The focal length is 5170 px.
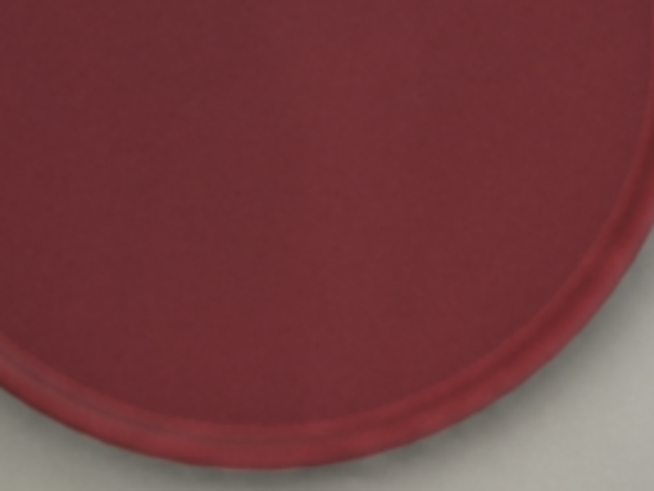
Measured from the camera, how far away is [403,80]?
52.9 cm

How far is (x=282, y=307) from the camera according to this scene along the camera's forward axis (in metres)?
0.525

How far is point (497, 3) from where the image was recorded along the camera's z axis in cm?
53.0

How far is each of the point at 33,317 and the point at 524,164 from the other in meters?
0.052

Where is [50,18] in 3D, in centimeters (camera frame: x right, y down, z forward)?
(-2.8, -2.3, 52.8)

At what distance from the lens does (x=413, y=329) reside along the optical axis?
0.525 m

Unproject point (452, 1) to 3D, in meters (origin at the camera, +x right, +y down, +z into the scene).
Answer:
(0.013, -0.025, 0.530)

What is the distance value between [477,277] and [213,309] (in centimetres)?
2.7

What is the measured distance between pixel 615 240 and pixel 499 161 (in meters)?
0.014

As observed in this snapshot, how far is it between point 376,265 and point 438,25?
26mm

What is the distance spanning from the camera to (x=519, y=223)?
0.527 metres

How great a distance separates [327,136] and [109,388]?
0.034 metres

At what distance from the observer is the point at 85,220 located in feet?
1.725

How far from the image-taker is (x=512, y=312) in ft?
1.725

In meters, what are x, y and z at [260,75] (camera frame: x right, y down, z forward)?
(-0.007, -0.017, 0.528)

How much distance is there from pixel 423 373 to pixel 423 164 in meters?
0.022

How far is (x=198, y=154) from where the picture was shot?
52.7 cm

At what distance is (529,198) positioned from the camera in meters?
0.527
